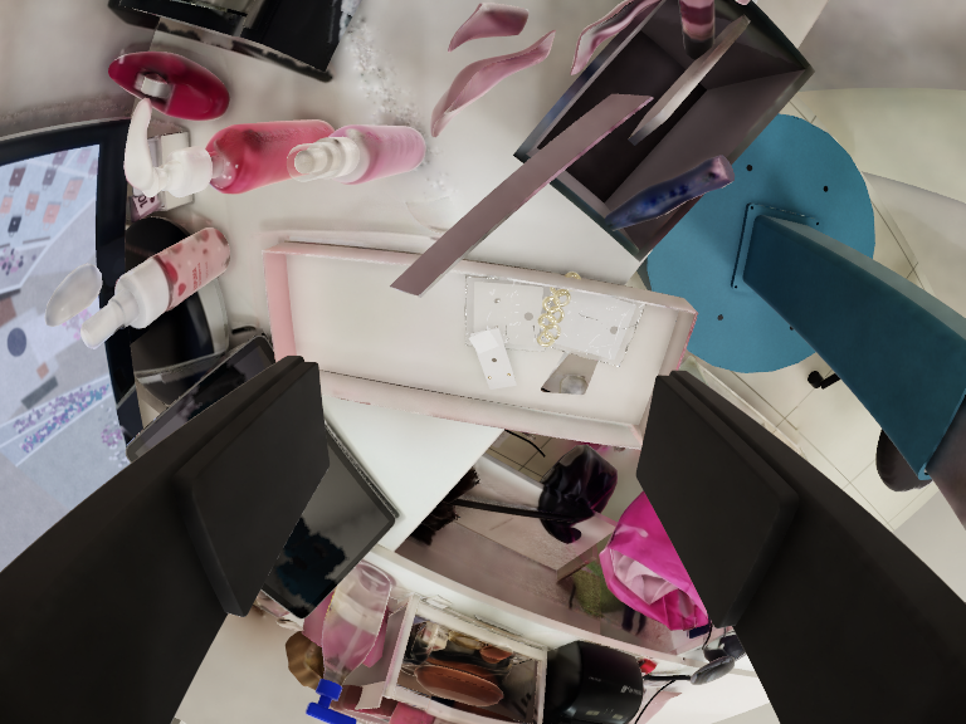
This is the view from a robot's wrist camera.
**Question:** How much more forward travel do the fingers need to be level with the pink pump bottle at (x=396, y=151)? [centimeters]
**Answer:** 17.1

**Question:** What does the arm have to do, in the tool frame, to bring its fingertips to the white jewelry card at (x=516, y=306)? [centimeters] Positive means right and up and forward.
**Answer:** +2.3, -2.2, +23.5

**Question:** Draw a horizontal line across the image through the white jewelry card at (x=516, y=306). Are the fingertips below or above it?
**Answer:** Below

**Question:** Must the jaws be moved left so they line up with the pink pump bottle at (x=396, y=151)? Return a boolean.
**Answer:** True

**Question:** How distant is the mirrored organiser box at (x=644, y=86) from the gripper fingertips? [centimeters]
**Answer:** 21.5

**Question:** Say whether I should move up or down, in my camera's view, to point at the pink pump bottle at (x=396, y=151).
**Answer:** up

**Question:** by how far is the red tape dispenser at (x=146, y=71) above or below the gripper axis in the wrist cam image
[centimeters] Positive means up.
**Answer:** +19.8

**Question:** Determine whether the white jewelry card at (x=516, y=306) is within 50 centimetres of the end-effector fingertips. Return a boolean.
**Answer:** True

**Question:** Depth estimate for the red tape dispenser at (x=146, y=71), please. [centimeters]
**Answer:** 21.4

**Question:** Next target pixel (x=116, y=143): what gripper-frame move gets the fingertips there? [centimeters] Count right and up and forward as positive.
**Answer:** -28.4, +13.0, +18.2

